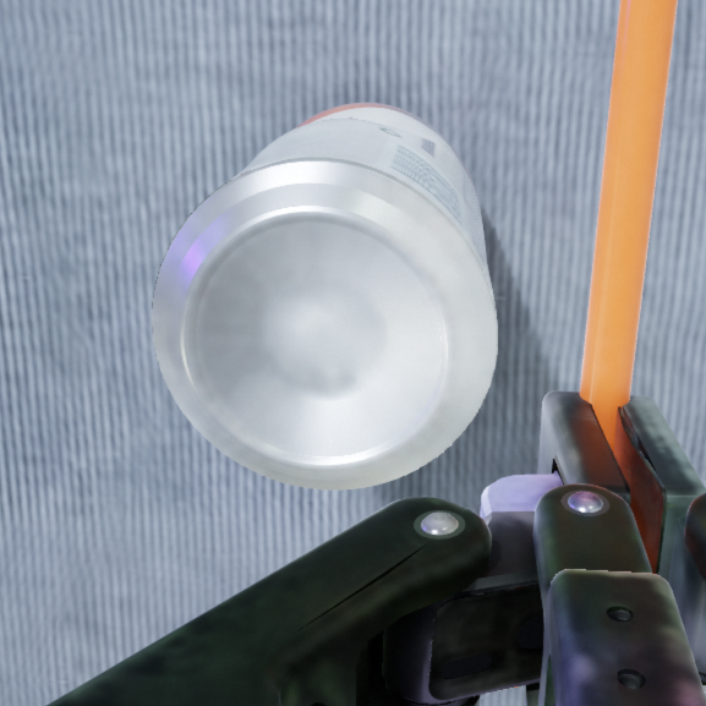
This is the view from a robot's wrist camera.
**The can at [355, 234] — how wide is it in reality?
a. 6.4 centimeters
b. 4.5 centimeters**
a

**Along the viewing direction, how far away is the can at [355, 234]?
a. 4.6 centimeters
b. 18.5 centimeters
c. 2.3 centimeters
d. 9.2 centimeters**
b

